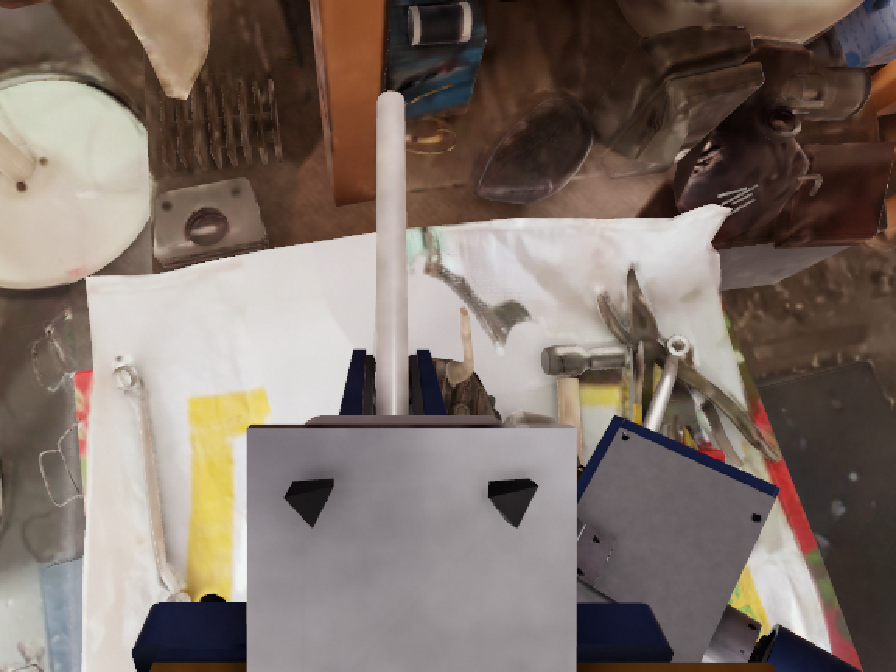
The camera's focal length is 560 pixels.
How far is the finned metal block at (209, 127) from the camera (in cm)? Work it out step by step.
Real size ≈ 14.1 cm
Edges: (162, 132), (278, 121)
Size in pixels = √((278 - 162)² + (132 - 121)²) = 117 px
Depth = focal length × real size / size in pixels = 560 × 14.1 / 117 = 67.5 cm
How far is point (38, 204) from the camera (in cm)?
86.8
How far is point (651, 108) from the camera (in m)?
0.603
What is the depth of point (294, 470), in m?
0.046
